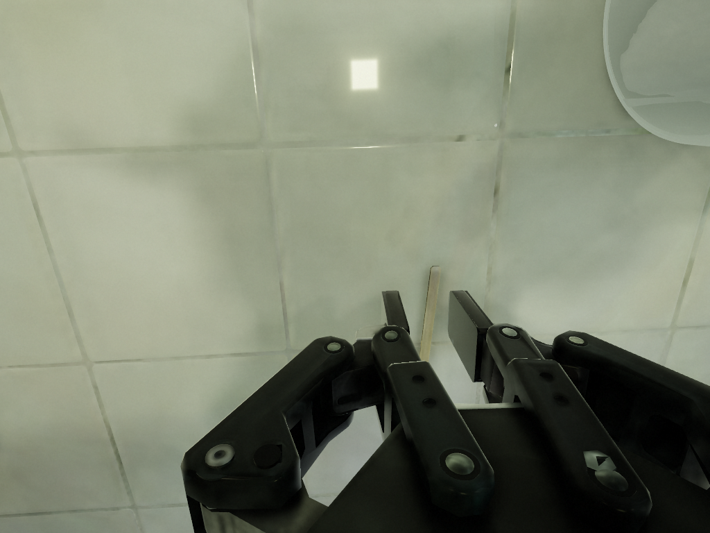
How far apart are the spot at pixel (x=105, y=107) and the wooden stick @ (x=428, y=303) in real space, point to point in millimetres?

Around 179mm.

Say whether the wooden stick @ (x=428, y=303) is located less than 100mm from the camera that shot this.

No.

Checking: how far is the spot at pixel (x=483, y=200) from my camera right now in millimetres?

Around 196mm.

